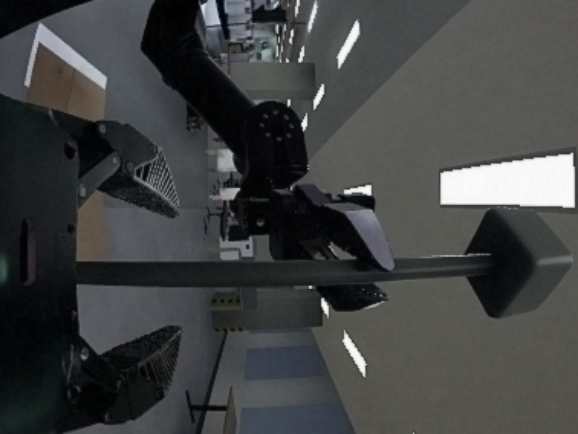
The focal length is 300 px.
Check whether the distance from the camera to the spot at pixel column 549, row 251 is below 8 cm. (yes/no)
no
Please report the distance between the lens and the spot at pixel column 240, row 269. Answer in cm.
18.9 cm
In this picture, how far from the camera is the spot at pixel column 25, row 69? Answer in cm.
104.9 cm
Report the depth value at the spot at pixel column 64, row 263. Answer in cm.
6.3 cm
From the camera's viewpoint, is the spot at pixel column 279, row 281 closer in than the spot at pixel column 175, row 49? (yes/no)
yes
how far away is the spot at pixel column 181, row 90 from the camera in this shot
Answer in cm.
39.9 cm
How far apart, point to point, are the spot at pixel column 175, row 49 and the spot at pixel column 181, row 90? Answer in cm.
6.8 cm
